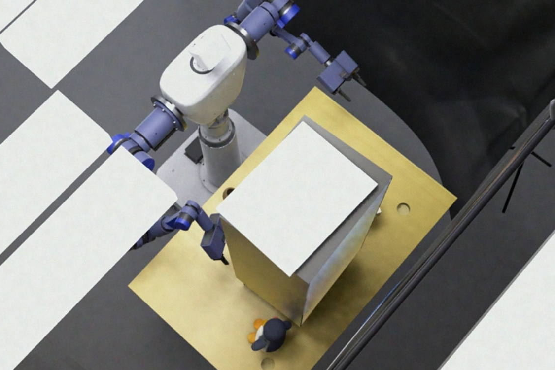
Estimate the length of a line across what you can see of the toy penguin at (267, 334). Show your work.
Real size ~ 14.1 cm
Opposite edges: (261, 350), (275, 316)
Size in pixels = sqrt((275 - 261)**2 + (350 - 316)**2) = 37 px
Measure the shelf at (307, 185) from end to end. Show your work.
Real size ~ 36.6 cm
Opposite edges: (252, 243), (339, 152)
Size in pixels = sqrt((339 - 252)**2 + (243 - 152)**2) = 126 px
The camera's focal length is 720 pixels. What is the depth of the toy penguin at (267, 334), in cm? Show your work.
Depth = focal length * real size / size in pixels = 720 * 14.1 / 37 = 274.4 cm
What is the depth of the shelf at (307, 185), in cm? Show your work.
Depth = focal length * real size / size in pixels = 720 * 36.6 / 126 = 209.1 cm
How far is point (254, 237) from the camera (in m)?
2.01
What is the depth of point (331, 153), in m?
2.06
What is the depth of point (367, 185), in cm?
203.4
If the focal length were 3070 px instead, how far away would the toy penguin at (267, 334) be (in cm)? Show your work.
Depth = focal length * real size / size in pixels = 3070 * 14.1 / 37 = 1169.9 cm
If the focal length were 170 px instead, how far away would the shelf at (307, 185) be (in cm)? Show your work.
Depth = focal length * real size / size in pixels = 170 * 36.6 / 126 = 49.4 cm
